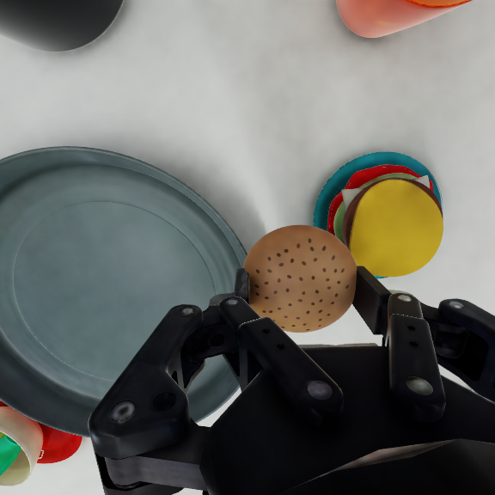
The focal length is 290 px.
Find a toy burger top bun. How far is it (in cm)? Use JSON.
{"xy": [305, 262], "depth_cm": 14.6}
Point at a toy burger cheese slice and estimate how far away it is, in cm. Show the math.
Location: (385, 215)
Endpoints: (388, 276), (407, 181)
Size in the image = √((407 − 388)² + (276 − 181)²) = 97 px
Real size ≈ 6.5 cm
Depth = focal length × real size / size in the image = 290 × 6.5 / 97 = 19.4 cm
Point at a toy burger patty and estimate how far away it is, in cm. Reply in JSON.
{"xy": [352, 209], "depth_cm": 18.8}
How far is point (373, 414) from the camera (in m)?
0.072
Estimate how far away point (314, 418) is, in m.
0.068
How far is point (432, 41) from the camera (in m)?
0.195
